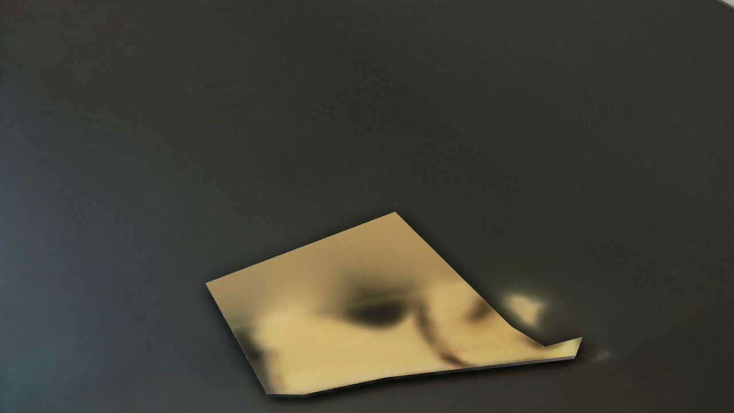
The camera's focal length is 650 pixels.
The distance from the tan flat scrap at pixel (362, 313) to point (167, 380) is 0.08 m.
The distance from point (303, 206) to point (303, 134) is 0.04 m.
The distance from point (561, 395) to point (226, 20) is 0.26 m.
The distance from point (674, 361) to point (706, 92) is 0.15 m.
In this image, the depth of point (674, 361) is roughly 0.24 m.
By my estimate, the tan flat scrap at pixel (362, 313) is 0.25 m from the camera.
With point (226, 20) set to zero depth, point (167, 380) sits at -0.13 m.
